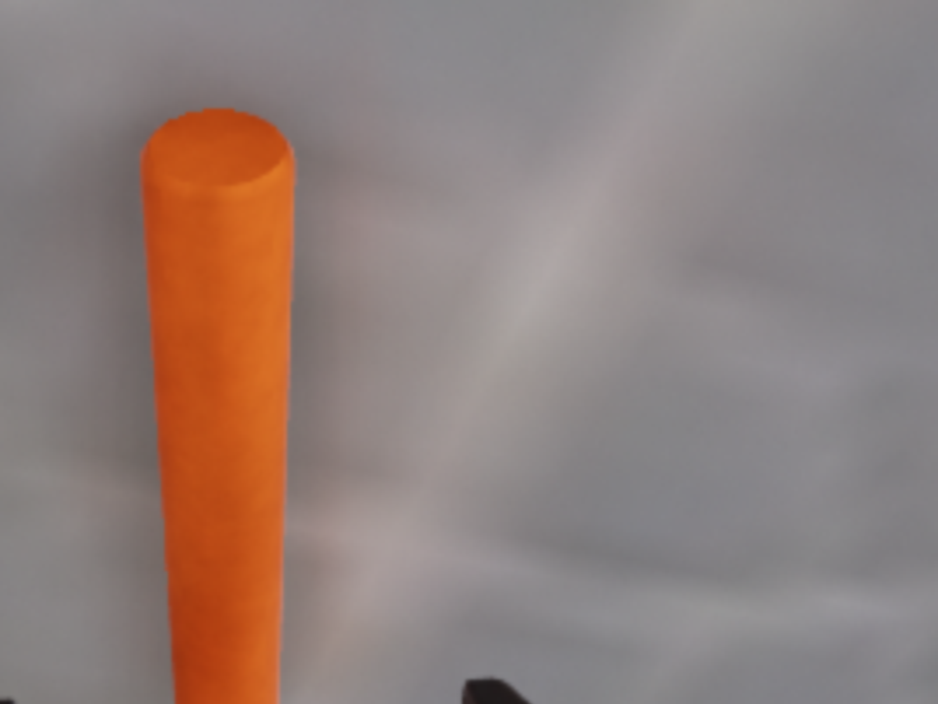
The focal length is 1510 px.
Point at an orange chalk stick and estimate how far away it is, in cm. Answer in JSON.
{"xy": [222, 653], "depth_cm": 13.5}
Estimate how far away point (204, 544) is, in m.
0.13
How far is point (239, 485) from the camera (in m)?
0.12
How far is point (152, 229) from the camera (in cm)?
10.9
